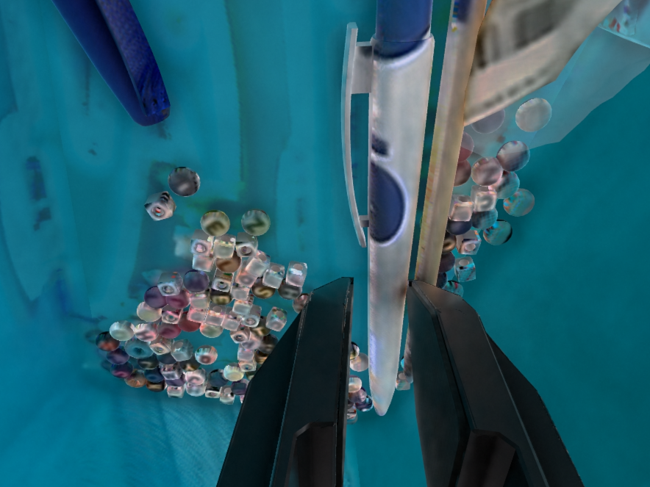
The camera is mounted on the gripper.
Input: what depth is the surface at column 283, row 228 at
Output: 10.2 centimetres.
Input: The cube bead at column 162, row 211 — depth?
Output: 9.5 centimetres.
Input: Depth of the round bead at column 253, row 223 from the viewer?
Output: 9.6 centimetres.
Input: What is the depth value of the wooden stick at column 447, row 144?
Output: 7.8 centimetres.
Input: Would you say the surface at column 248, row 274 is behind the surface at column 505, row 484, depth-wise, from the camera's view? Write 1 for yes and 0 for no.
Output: 1
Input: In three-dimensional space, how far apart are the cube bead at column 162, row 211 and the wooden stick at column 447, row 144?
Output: 6.5 centimetres.
